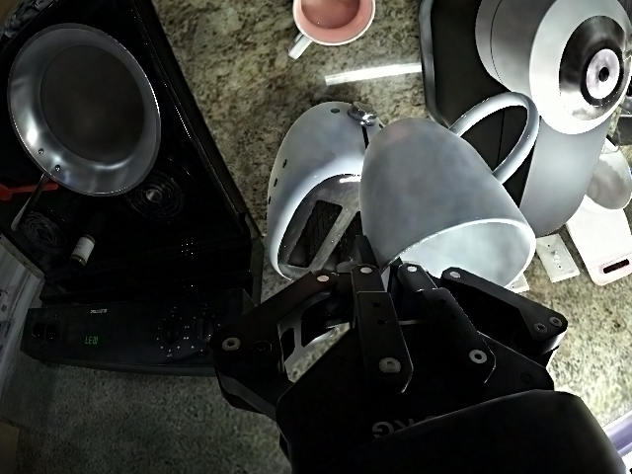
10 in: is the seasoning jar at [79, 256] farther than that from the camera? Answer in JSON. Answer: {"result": true}
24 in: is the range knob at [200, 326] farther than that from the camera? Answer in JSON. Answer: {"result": false}
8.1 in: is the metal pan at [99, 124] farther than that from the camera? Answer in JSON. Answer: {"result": true}
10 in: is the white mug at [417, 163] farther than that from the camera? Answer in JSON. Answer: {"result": false}
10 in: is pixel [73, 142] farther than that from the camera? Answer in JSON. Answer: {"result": true}
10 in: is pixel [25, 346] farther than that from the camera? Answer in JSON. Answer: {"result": true}
